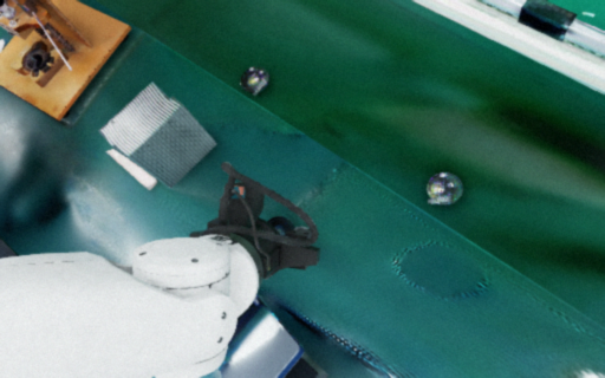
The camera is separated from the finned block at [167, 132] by 66.7 centimetres.
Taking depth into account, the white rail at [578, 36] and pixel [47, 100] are 74.6 centimetres apart.
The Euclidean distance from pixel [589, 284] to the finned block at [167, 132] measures 52.6 centimetres.
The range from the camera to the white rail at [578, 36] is 63.9 centimetres.
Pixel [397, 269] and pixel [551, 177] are 21.9 centimetres apart.
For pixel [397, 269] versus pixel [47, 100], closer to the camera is pixel [397, 269].
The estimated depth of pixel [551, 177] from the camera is 65.6 centimetres.
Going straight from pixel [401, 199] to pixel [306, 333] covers 20.5 centimetres.
